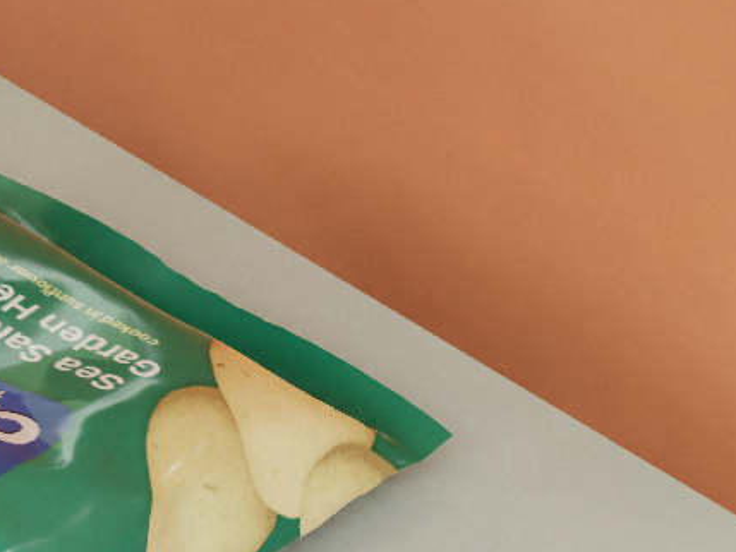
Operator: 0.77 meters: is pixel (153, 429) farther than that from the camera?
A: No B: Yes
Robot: B
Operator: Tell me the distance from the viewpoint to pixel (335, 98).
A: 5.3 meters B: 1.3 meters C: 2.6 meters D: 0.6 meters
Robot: B
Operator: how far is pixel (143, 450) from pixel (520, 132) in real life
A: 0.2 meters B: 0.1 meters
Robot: B
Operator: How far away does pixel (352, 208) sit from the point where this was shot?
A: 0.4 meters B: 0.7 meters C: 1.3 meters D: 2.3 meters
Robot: C
